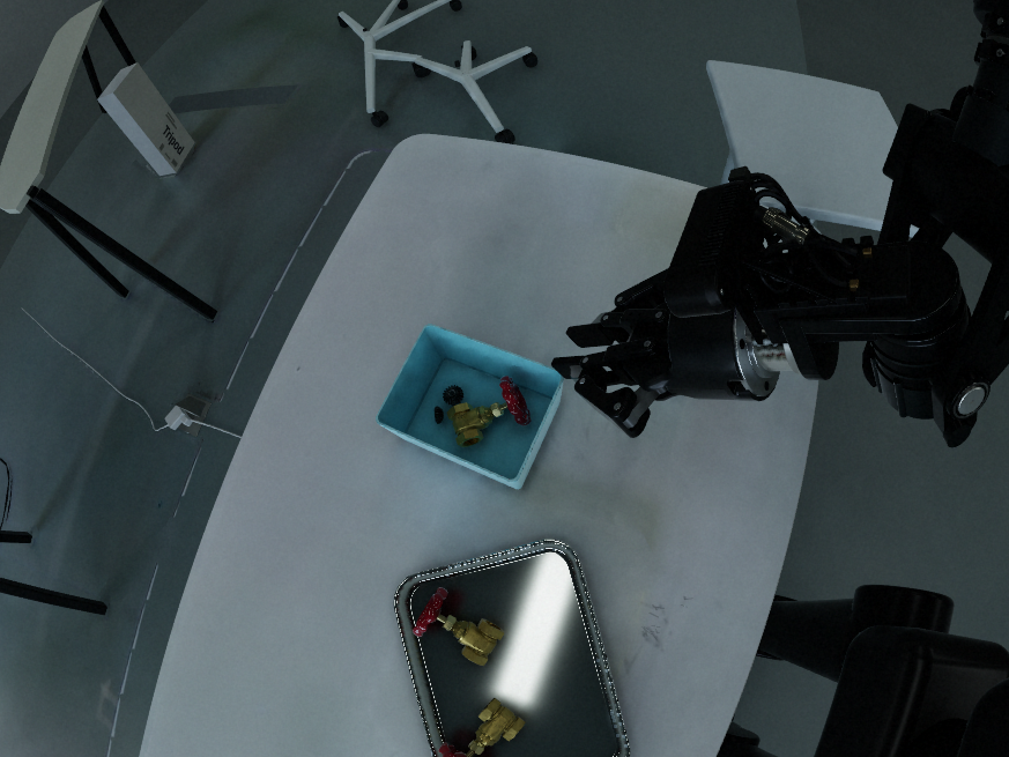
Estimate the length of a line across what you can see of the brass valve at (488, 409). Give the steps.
Actual span ≈ 7.3 cm
Endpoints: (451, 423), (524, 397)
Apparent span = √((524 − 451)² + (423 − 397)²) = 77 px
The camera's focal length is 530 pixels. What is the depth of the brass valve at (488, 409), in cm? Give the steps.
Distance = focal length × actual span ÷ apparent span = 530 × 7.3 ÷ 77 = 50.2 cm
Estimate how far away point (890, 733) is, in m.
0.290
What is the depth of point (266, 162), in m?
1.764
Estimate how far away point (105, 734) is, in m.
1.228
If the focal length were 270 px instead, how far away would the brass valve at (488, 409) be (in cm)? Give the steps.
Distance = focal length × actual span ÷ apparent span = 270 × 7.3 ÷ 77 = 25.6 cm
